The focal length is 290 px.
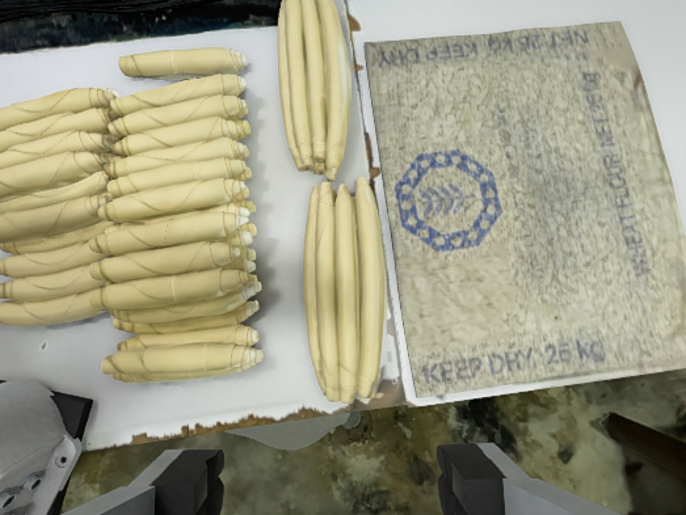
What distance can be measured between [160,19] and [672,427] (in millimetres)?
2230

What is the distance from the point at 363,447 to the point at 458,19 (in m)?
1.410

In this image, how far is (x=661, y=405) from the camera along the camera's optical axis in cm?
130.6

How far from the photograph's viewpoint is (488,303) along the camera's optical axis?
431 millimetres

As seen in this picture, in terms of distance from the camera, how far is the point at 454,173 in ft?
1.495

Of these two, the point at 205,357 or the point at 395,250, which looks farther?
the point at 395,250

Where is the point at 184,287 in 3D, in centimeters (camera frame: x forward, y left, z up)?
(34.1, 19.4, -3.7)

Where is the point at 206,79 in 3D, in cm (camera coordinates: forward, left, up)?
(40.4, 19.6, 25.4)

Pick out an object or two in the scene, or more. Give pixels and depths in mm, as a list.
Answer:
- grey woven sack (476,199): 452 mm
- black plastic sheet (64,33): 455 mm

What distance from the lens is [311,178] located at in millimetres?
448

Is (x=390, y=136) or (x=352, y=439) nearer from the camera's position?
(x=390, y=136)

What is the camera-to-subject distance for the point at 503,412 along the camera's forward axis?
1263 millimetres

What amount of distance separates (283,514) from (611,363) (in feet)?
4.339

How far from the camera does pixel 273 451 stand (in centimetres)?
118.7

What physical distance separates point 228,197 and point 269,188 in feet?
0.271

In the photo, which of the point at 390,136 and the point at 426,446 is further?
the point at 426,446

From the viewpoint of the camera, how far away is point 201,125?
39.1cm

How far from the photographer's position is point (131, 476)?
3.749 ft
